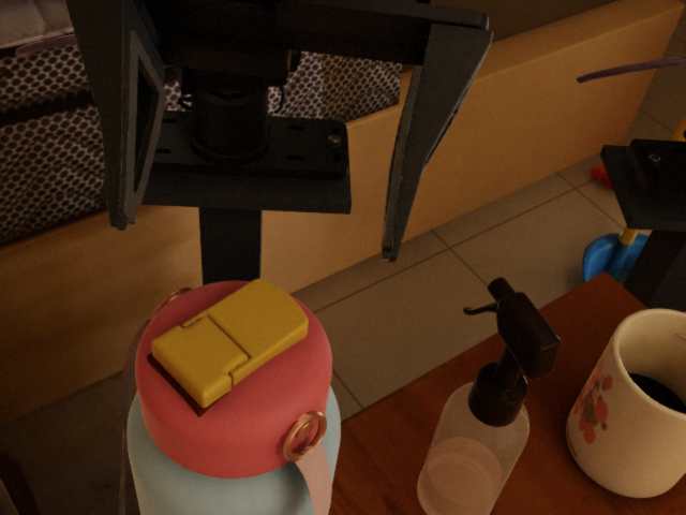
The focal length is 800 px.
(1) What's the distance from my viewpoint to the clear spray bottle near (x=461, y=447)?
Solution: 17.0 inches
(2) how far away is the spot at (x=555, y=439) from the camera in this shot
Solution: 21.4 inches
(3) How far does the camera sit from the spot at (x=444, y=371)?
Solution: 22.5 inches
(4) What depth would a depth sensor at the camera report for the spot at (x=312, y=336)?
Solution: 11.2 inches
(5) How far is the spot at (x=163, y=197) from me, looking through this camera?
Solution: 26.3 inches
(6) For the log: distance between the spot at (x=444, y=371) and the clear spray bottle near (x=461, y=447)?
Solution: 5.6 inches
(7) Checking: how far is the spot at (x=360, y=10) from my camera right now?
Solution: 10.3 inches
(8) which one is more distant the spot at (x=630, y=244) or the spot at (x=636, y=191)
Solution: The spot at (x=630, y=244)
